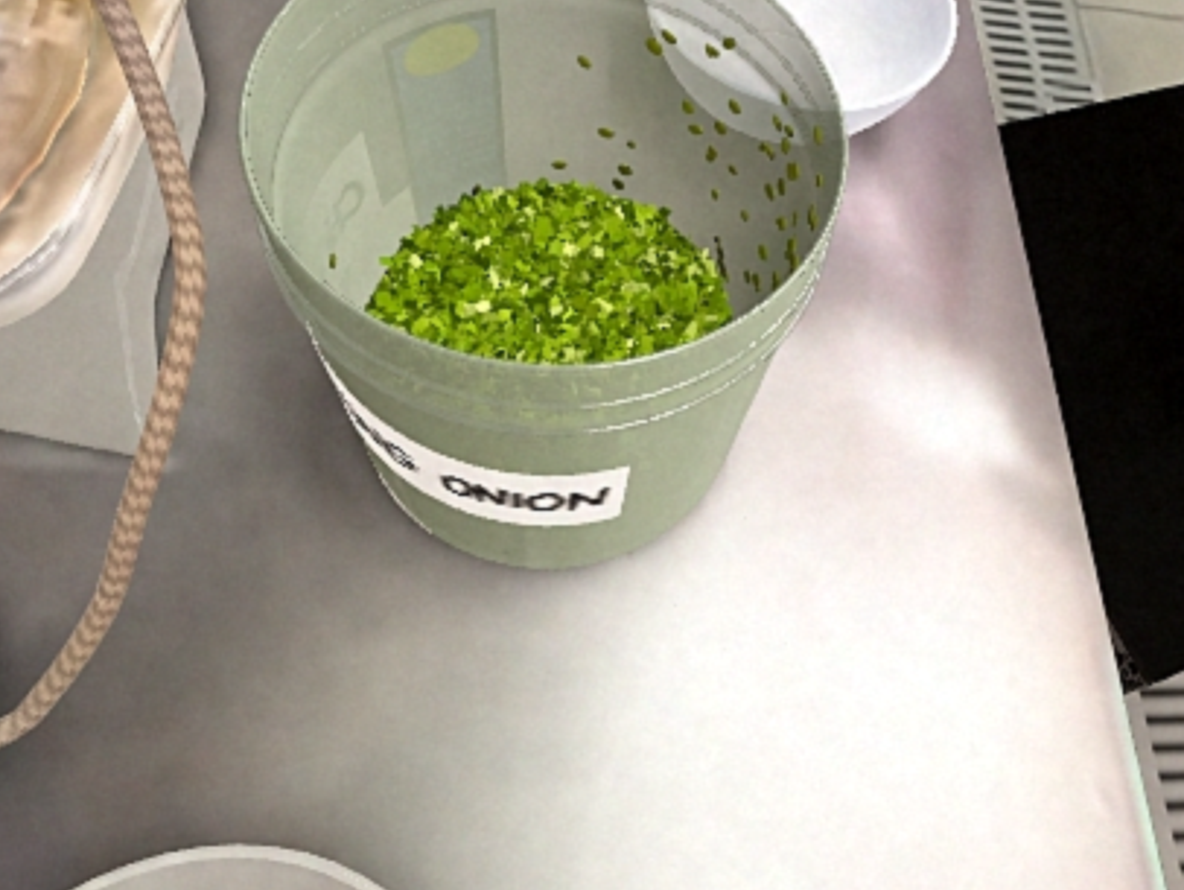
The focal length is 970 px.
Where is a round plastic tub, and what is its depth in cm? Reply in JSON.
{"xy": [561, 360], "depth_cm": 25.7}
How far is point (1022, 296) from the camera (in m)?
0.338
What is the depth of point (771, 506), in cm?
28.5
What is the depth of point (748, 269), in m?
0.266
